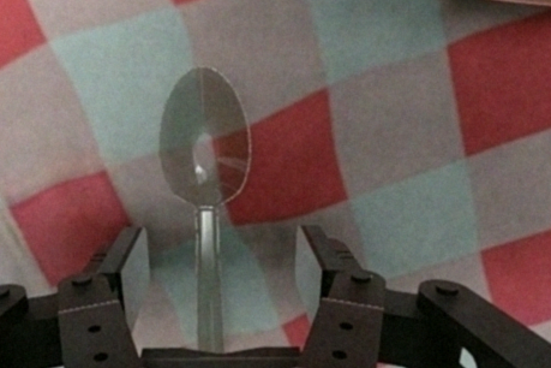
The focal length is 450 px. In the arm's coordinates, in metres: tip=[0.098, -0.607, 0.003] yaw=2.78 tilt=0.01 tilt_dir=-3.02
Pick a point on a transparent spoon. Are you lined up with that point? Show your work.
Transparent spoon: at (213, 98)
Where the gripper would land: (221, 240)
Error right in the image ≈ -0.001 m
Error up in the image ≈ 0.052 m
Image right, in the arm's axes = (cos(yaw), sin(yaw)) = (cos(2.78), sin(2.78)) = (-0.935, 0.354)
Image up, in the arm's axes = (-sin(yaw), cos(yaw)) = (-0.354, -0.935)
Move = error right * image right + error up * image up = -0.001 * (-0.935, 0.354) + 0.052 * (-0.354, -0.935) = (-0.017, -0.049) m
Target = tip + move = (0.098, -0.607) + (-0.017, -0.049) = (0.081, -0.656) m
Distance to move = sqrt((-0.017)^2 + (-0.049)^2) = 0.052 m
Lined up (within 0.02 m)? 0.052 >= 0.02, so no
